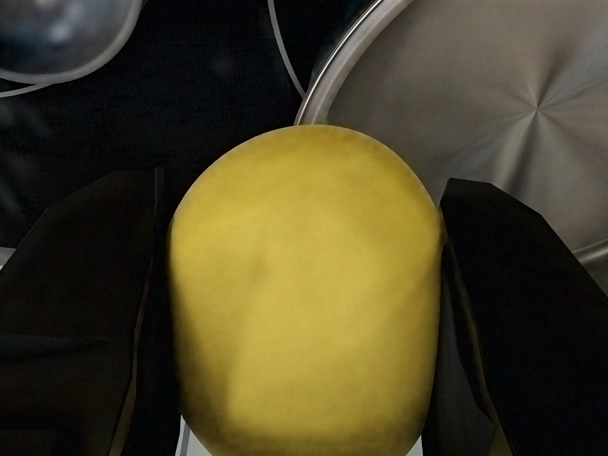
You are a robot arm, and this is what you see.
[request] Tell me the distance between the camera and the spot at column 335, row 63.
[reply] Maybe 100mm.
[request] what's the real distance the yellow potato at column 306, row 287 to the spot at column 135, row 58
[reply] Roughly 85mm.
[request] Out of the yellow potato at column 306, row 287 and the spot at column 435, row 168, which one is the farther away?
[reply] Looks like the spot at column 435, row 168.
[request] Along the viewing direction, how far away is the spot at column 239, row 375?
[reply] Approximately 65mm.
